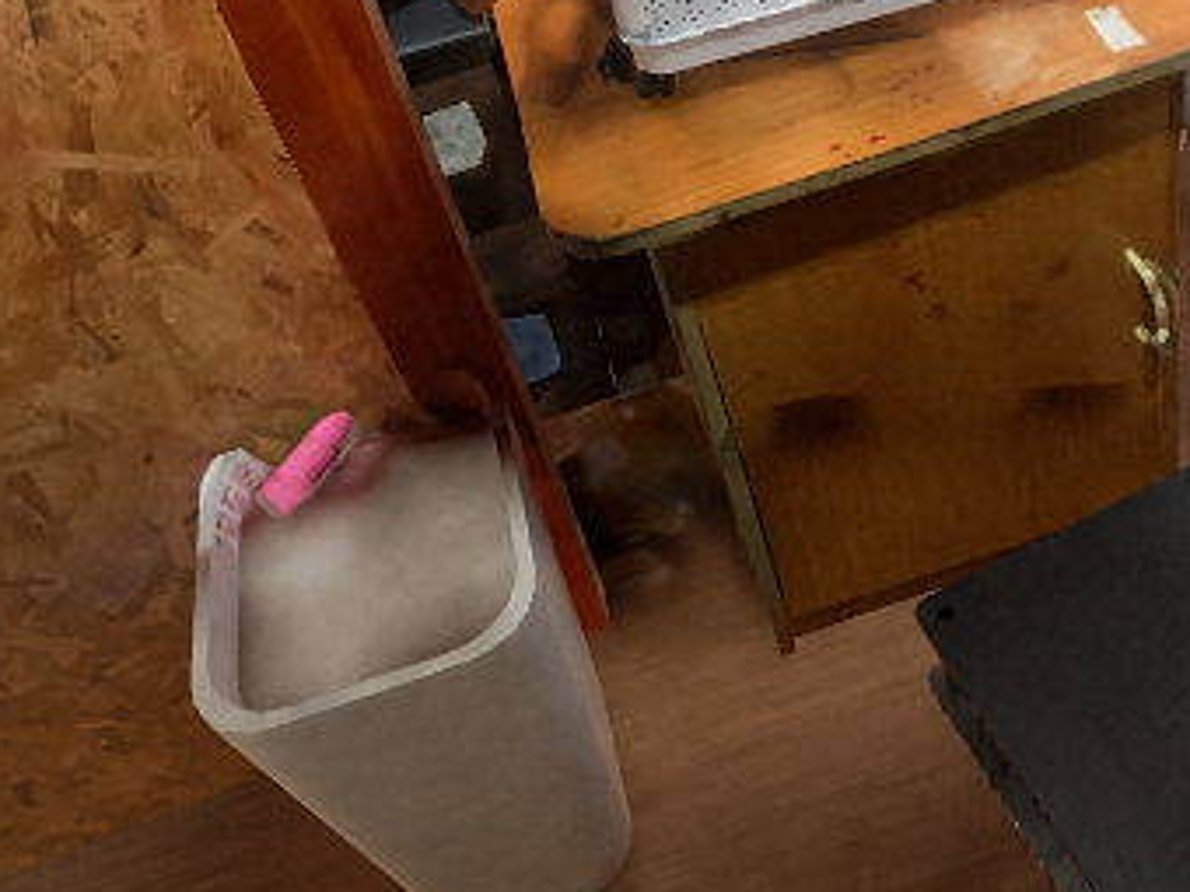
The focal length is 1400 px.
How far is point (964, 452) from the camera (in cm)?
129.4
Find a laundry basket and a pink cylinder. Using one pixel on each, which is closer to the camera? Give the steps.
Laundry basket: at (390, 683), depth ≈ 97.3 cm
Pink cylinder: at (288, 498), depth ≈ 115.2 cm
Depths: 97.3 < 115.2
Answer: laundry basket
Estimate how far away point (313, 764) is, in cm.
101.0
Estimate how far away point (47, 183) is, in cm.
98.8
